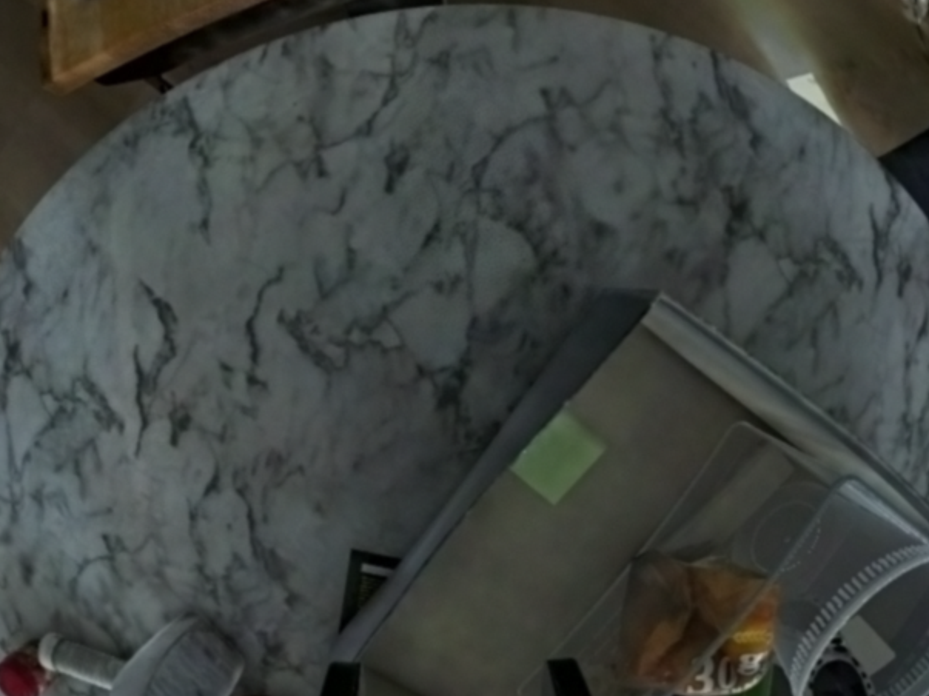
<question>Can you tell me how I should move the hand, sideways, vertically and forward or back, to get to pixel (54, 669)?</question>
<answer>Left by 31.0 centimeters, down by 22.2 centimeters, forward by 22.8 centimeters.</answer>
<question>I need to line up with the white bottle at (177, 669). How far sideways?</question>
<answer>Left by 16.5 centimeters.</answer>
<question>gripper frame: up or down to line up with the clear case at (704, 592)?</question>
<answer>Down.</answer>
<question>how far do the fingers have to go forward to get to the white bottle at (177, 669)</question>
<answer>18.9 centimeters.</answer>
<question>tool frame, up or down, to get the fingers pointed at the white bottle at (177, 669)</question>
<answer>Down.</answer>
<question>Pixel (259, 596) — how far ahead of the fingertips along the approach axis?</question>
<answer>25.0 centimeters.</answer>
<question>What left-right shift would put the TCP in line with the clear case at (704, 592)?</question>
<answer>Right by 13.3 centimeters.</answer>
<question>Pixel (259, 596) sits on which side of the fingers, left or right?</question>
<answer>Left.</answer>
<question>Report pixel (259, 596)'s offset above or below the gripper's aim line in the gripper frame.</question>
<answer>Down by 12.6 centimeters.</answer>
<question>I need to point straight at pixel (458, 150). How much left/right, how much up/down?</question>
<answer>Right by 1.4 centimeters, up by 17.5 centimeters.</answer>
